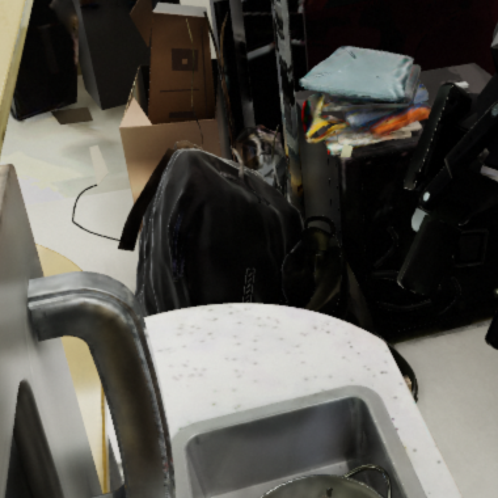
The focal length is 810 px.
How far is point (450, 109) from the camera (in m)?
0.41
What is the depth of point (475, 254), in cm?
166.2
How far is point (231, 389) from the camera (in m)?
0.74
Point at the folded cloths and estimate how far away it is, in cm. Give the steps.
Pixel: (385, 98)
Endpoints: (301, 114), (417, 79)
Size in the image = sqrt((417 - 301)^2 + (114 - 79)^2) = 121 px
Real size ≈ 22.5 cm
Distance = focal length * real size / size in the image = 810 * 22.5 / 121 = 150.6 cm
